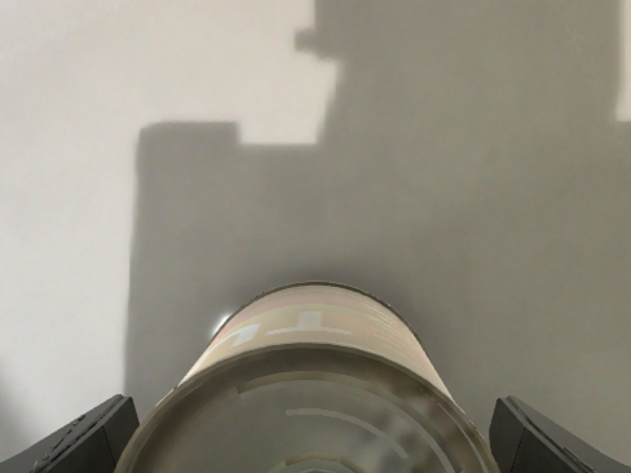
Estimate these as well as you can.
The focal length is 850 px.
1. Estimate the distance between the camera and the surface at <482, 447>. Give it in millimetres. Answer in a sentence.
It's about 108 millimeters away.
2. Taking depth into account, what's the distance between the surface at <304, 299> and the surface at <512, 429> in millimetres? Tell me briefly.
Just about 46 millimeters.
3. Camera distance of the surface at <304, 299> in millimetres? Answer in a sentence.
It's about 159 millimeters away.
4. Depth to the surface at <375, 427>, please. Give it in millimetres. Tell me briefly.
112 millimeters, roughly.
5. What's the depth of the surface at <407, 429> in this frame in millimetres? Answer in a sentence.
The camera is 112 millimeters from the surface at <407, 429>.
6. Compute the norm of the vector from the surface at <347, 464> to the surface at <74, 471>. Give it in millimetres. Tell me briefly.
Around 37 millimeters, point to point.
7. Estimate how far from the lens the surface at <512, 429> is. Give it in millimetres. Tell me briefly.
Depth: 134 millimeters.
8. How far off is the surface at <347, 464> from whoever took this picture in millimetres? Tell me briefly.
111 millimeters from the camera.
